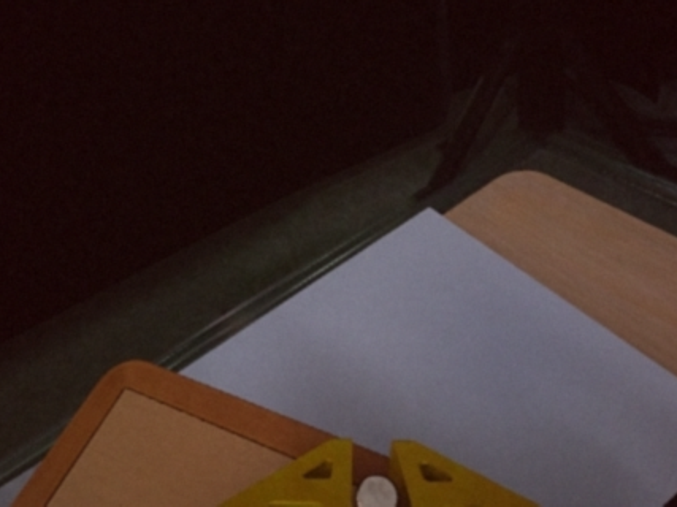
How far apart, point to point, are the point at (439, 262) and the point at (673, 227)? Give it in centimetres. Round it. Leave out the unit. -> 92
Which is more close to camera, the point at (485, 125) or the point at (333, 285)? -> point at (333, 285)
How far is the point at (673, 227) from where the picture was taken? Give it in centimetres. Round it. Leave out the unit. -> 99
How far is the point at (333, 285) located from the point at (203, 0)? Give it in centimetres. Round it. Leave out the unit. -> 74
Camera distance of the point at (439, 262)? Give it in centimetres. Round it. Leave out the unit. -> 30
How far is the point at (148, 425) from the point at (485, 125)? Give it in centimetres. Round it. Leave out the unit. -> 139
whats closer to the camera the point at (203, 0) or the point at (148, 425) -> point at (148, 425)
In this picture, how far from the camera is the point at (195, 111)? Give it in centimetres. Round it. Leave out the unit. -> 96
